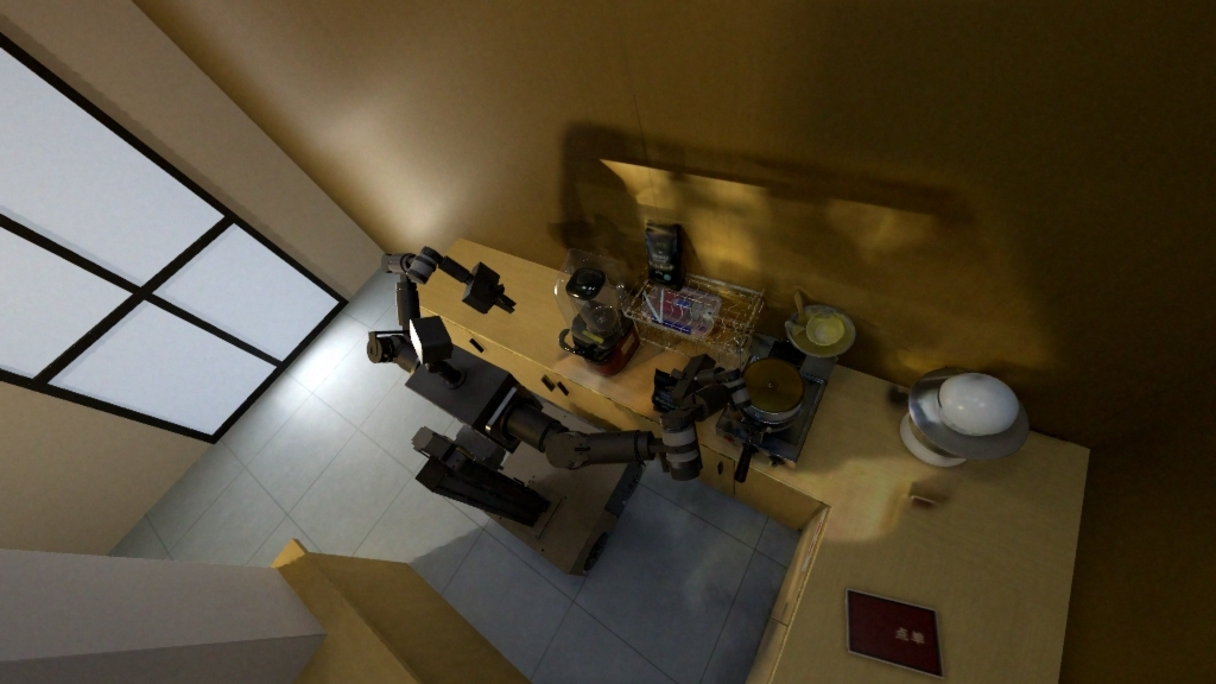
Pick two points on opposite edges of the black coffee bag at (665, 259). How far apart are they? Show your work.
True span ≈ 22.4 cm
Edges: (663, 225), (668, 289)
Span in the image = sqrt((668 - 663)^2 + (289 - 225)^2) = 64 px
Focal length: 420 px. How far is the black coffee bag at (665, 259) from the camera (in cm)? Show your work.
Distance from the camera = focal length * true span / span in the image = 420 * 22.4 / 64 = 147.0 cm
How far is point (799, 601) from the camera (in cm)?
114.2
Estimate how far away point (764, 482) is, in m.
1.43
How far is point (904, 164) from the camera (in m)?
0.80
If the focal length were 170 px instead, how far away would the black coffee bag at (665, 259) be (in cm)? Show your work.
Distance from the camera = focal length * true span / span in the image = 170 * 22.4 / 64 = 59.5 cm
